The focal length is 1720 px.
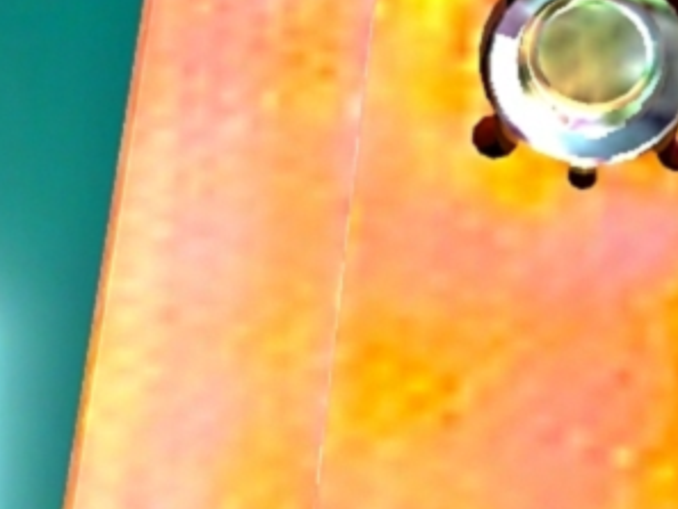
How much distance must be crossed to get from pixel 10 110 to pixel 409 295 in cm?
5.6

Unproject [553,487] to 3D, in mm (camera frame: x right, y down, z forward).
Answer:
(13, 14, 103)

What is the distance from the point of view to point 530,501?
0.10m

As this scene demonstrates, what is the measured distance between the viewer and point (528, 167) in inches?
4.27

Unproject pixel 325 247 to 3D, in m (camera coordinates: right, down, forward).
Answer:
(-0.001, 0.000, 0.110)

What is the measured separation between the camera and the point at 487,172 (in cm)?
10.9

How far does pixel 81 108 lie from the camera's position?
0.15 m

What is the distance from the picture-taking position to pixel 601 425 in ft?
0.34

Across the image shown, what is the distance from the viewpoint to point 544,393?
0.10m

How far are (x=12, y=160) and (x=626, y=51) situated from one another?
6.1cm

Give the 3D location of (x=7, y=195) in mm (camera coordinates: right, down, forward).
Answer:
(-28, -5, 148)

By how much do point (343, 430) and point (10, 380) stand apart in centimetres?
4.7

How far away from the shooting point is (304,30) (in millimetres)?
114

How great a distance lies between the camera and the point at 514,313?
0.347 ft

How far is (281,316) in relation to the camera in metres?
0.11

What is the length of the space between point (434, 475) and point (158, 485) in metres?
0.02

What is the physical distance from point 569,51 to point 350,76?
14 millimetres
